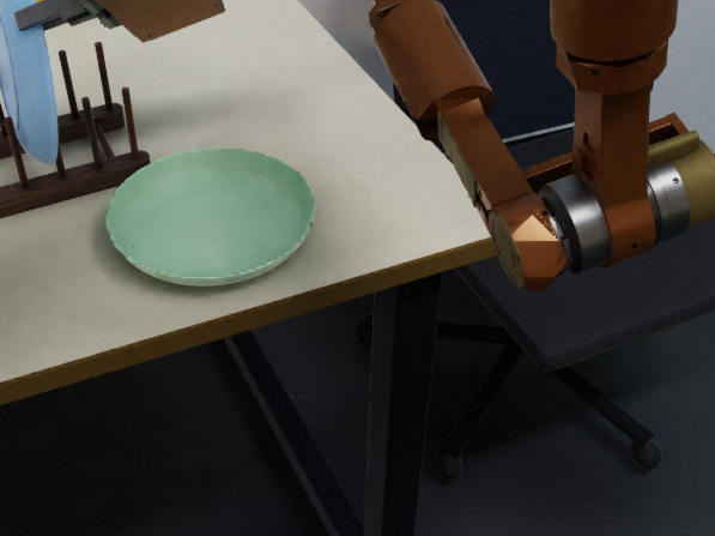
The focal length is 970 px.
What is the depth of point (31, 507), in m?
1.60
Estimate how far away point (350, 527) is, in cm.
143.5
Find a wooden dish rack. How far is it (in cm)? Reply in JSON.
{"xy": [113, 120], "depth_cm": 104.2}
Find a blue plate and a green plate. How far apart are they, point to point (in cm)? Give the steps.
Blue plate: at (35, 121), depth ≈ 87.1 cm
Green plate: at (268, 200), depth ≈ 94.1 cm
Offset across the image ≈ 21.9 cm
Depth offset = 94.1 - 87.1 = 7.0 cm
Straight-line distance = √(offset across the image² + depth offset²) = √(21.9² + 7.0²) = 23.0 cm
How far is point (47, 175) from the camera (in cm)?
96.2
